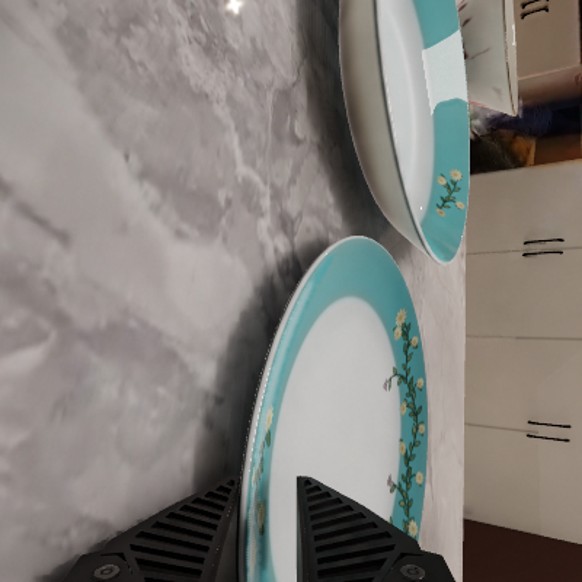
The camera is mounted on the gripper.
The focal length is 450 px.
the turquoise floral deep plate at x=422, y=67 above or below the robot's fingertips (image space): Above.
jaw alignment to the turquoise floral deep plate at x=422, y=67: 10.1 cm to the right and 23.6 cm up.
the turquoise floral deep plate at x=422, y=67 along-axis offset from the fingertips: 17.8 cm.
